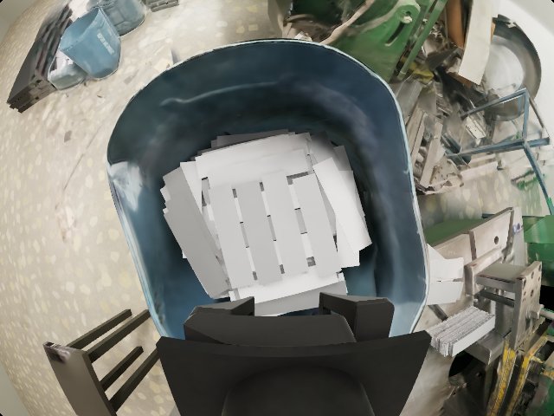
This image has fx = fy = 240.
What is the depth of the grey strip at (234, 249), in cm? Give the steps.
Physical size: about 15.0 cm
Edge pixels: (219, 187), (243, 285)
Size in pixels = sqrt((243 - 219)^2 + (285 - 187)^2) = 101 px
Distance = focal length * physical size / size in pixels = 240 * 15.0 / 101 = 35.6 cm
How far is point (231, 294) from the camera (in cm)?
34.8
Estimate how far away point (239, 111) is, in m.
0.361
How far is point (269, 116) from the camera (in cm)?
39.7
